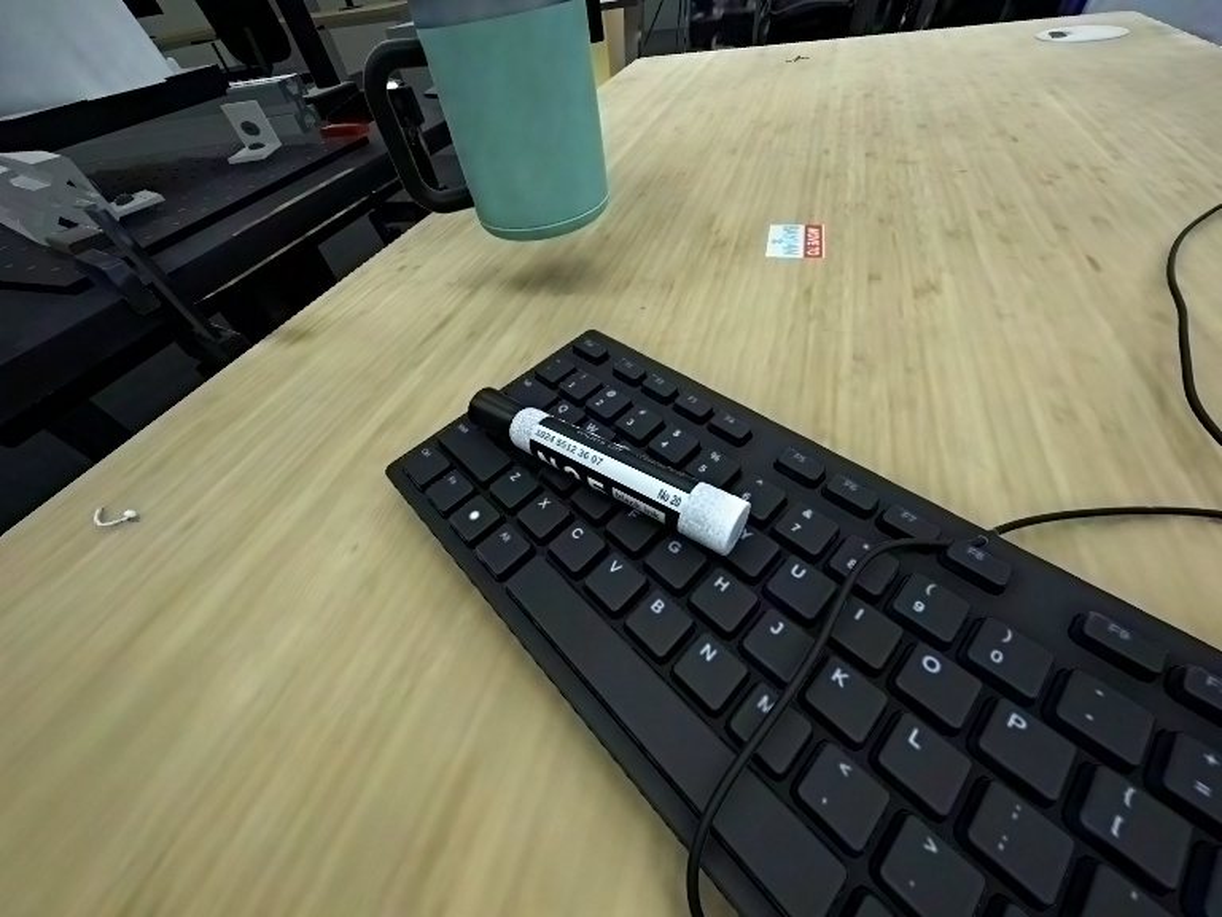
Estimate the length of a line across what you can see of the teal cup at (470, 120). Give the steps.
Real size ≈ 12.3 cm
Endpoints: (378, 131), (598, 105)
Size in the image = √((598 - 378)² + (131 - 105)²) = 222 px
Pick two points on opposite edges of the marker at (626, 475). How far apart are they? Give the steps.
Real size ≈ 1.7 cm
Endpoints: (615, 498), (638, 453)
Size in the image = √((638 - 615)² + (498 - 453)²) = 51 px
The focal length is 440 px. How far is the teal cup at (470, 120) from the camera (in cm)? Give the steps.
Distance = focal length × real size / size in the image = 440 × 12.3 / 222 = 24.4 cm
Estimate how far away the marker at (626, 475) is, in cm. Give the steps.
Distance = focal length × real size / size in the image = 440 × 1.7 / 51 = 14.7 cm
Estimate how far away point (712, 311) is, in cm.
27.6
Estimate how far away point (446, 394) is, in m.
0.254
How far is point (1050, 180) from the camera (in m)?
0.336
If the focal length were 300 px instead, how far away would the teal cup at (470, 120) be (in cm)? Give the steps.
Distance = focal length × real size / size in the image = 300 × 12.3 / 222 = 16.6 cm
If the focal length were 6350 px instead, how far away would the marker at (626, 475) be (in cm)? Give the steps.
Distance = focal length × real size / size in the image = 6350 × 1.7 / 51 = 211.7 cm
